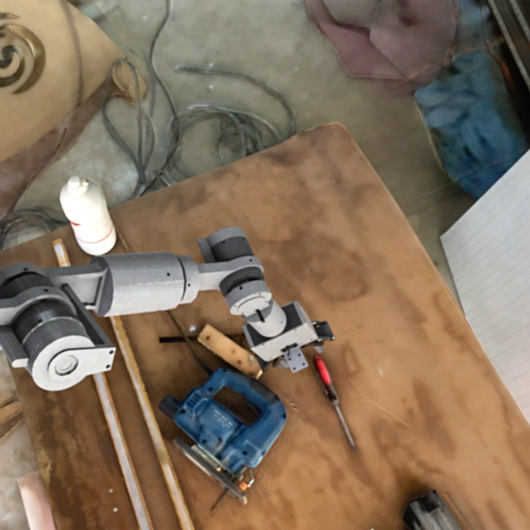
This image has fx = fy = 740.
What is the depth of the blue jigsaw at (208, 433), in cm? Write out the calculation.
True span ~ 20.0 cm
Opposite edges: (160, 411), (262, 459)
Apparent span = sqrt((262 - 160)**2 + (459 - 411)**2) = 113 px
Distance from the camera = focal length * true span / apparent span = 740 * 20.0 / 113 = 131.0 cm
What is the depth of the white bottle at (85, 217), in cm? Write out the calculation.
True span ~ 7.3 cm
Opposite edges: (71, 223), (107, 210)
Apparent span = sqrt((107 - 71)**2 + (223 - 210)**2) = 38 px
Distance from the camera = focal length * true span / apparent span = 740 * 7.3 / 38 = 142.2 cm
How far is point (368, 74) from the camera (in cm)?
273.3
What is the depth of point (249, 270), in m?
0.936
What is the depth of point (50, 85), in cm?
259.7
